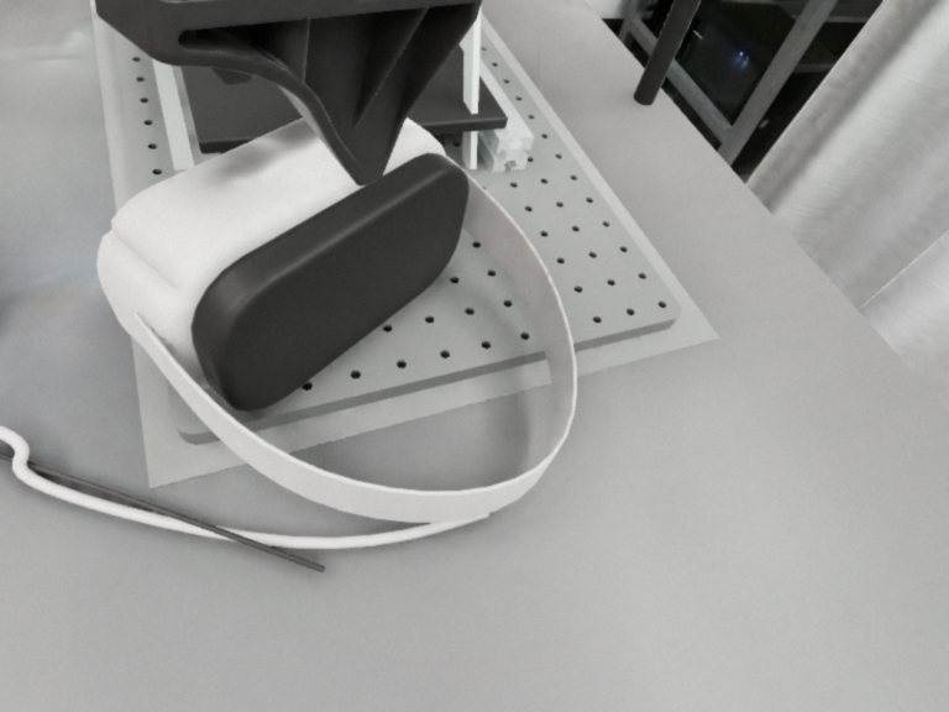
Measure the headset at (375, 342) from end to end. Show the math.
True size ≈ 19.4 cm
Opposite edges: (219, 155), (510, 503)
Apparent size = √((510 - 219)² + (503 - 155)²) = 454 px
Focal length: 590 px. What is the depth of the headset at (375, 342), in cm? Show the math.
Depth = focal length · true size / apparent size = 590 · 19.4 / 454 = 25.2 cm
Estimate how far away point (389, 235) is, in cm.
27.3
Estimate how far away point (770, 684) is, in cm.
27.1
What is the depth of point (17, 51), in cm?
42.9
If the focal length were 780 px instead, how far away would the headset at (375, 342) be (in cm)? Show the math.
Depth = focal length · true size / apparent size = 780 · 19.4 / 454 = 33.3 cm
